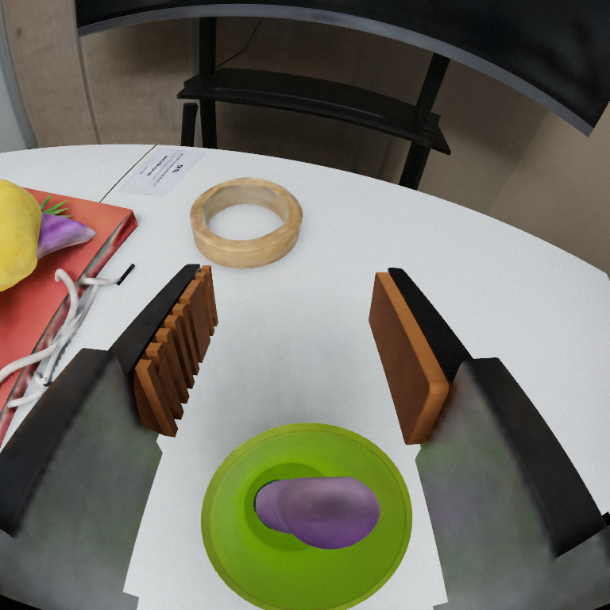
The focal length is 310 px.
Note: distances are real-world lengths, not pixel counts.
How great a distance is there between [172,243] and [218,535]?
240 mm

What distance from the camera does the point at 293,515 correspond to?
82mm

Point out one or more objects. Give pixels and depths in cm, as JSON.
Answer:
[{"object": "yellow plush toy", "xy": [25, 226], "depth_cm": 16.1}, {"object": "tan ring", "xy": [276, 248], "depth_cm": 24.4}, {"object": "purple toy eggplant", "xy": [332, 515], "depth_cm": 7.9}]

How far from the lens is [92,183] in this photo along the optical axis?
0.298 m

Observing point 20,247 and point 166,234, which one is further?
point 166,234

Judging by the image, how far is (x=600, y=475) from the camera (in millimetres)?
172

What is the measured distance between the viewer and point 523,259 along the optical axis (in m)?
0.323

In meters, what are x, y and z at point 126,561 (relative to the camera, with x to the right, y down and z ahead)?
(-0.025, 0.036, 0.027)

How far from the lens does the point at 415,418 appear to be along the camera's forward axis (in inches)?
1.64

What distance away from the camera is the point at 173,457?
0.163 metres

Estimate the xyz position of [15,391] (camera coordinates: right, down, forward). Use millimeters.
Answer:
(-221, 66, 151)

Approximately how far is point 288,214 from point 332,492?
223mm

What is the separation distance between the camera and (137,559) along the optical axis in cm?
12.0

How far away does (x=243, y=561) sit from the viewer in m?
0.090

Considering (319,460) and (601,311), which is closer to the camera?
(319,460)

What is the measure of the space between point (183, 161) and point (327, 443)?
0.361m

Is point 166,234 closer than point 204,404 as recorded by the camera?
No

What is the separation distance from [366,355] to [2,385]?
287mm
